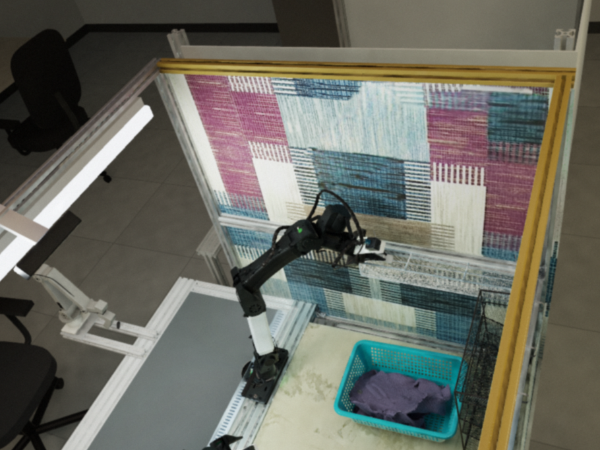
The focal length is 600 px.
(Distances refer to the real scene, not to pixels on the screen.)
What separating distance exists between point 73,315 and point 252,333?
2.623 ft

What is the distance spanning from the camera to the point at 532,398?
1.76 m

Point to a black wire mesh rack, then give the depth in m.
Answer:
[483,397], 1.368 m

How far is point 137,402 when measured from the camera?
78.70 inches

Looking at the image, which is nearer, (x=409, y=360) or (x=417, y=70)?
(x=417, y=70)

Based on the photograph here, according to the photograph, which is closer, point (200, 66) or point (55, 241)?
point (55, 241)

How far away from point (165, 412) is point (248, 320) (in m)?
0.49

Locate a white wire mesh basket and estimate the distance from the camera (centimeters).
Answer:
(421, 273), 165.4 centimeters

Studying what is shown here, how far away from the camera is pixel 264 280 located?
5.386 feet

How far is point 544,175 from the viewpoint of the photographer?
3.278ft

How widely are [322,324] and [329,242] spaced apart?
0.56 meters

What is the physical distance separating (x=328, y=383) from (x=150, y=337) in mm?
694

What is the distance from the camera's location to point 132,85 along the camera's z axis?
152.7 cm

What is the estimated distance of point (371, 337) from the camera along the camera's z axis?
78.69 inches

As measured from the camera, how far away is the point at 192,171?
1851 mm

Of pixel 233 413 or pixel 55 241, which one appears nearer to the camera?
pixel 55 241

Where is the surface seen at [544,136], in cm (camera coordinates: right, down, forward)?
(43.6, -15.8, 105.9)

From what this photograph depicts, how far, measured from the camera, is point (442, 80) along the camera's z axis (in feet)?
4.25

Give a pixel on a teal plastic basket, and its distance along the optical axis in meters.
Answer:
(366, 359), 1.891 meters

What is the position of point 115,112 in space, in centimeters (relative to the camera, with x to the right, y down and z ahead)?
(-45.6, -27.8, 148.1)
